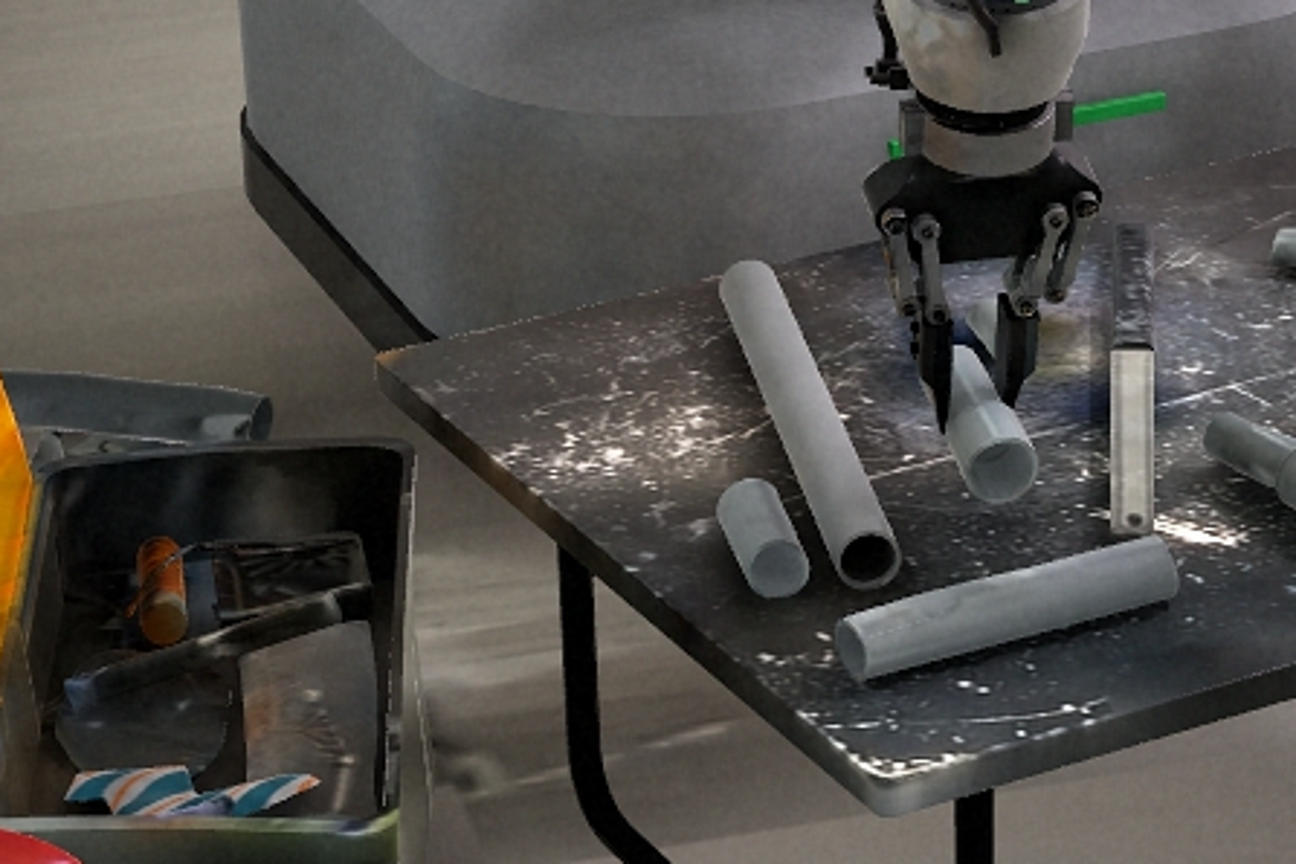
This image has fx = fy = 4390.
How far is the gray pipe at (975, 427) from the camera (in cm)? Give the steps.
Actual span ≈ 2.8 cm
Endpoints: (948, 442), (1009, 409)
Apparent span = √((1009 - 948)² + (442 - 409)²) = 69 px
Distance from the camera = focal length · actual span / apparent span = 4390 · 2.8 / 69 = 178.1 cm
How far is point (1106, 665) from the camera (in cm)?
170.8
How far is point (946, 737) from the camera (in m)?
1.660
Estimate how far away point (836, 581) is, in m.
1.780
